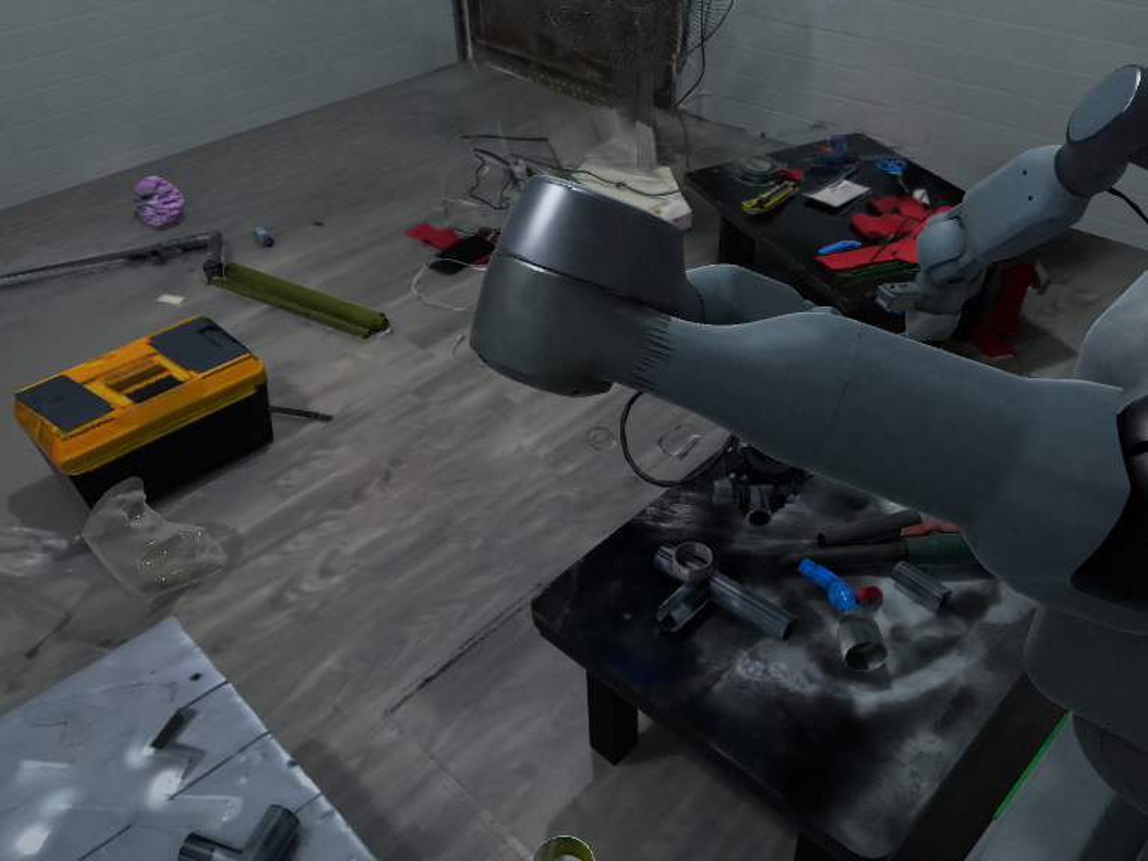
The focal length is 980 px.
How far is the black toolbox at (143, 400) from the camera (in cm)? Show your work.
Physical size ≈ 27.3 cm
Endpoints: (120, 347), (182, 490)
Apparent size = √((182 − 120)² + (490 − 347)²) = 156 px
Distance = focal length × physical size ÷ apparent size = 980 × 27.3 ÷ 156 = 171.5 cm
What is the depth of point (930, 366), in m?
0.512
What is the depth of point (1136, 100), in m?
1.016
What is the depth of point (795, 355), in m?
0.511
